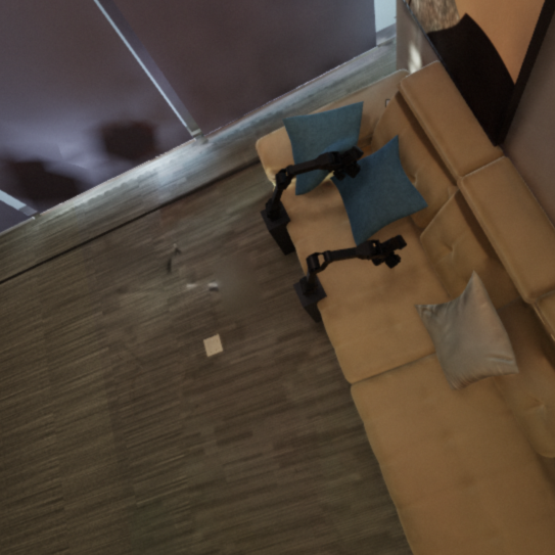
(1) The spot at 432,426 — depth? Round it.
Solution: 206 cm
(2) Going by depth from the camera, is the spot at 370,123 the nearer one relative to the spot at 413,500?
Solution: nope
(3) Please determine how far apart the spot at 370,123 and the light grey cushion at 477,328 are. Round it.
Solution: 125 cm
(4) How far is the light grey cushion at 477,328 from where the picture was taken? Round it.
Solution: 184 cm
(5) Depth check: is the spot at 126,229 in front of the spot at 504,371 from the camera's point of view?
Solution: nope
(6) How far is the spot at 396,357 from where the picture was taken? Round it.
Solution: 219 cm
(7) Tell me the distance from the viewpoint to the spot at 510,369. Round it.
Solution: 173 cm
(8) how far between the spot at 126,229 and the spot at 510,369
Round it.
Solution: 269 cm
